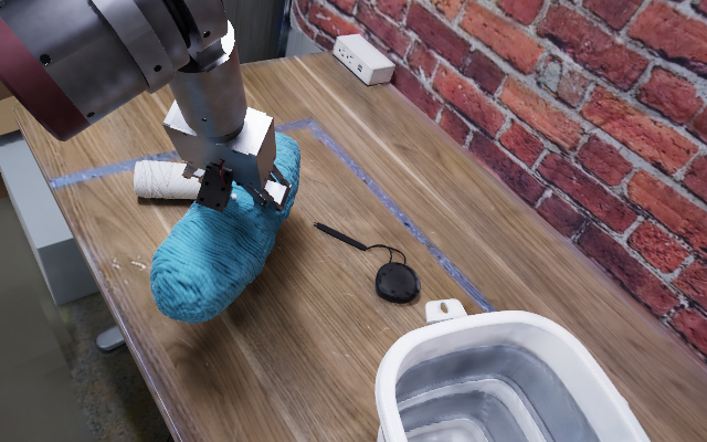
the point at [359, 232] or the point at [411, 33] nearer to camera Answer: the point at [359, 232]
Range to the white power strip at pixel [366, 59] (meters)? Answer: 1.106 m
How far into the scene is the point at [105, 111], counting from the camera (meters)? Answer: 0.251 m
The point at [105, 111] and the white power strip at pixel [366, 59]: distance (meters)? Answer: 0.921 m
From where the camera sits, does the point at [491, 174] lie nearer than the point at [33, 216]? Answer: yes
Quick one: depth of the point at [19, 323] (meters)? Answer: 1.442 m
